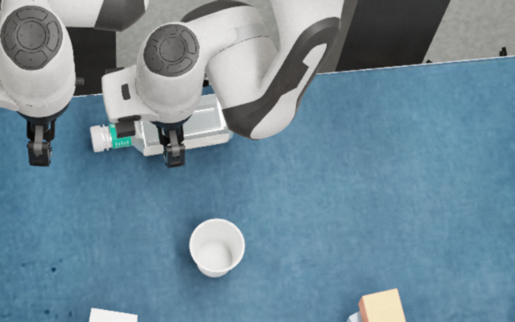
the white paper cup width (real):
7cm
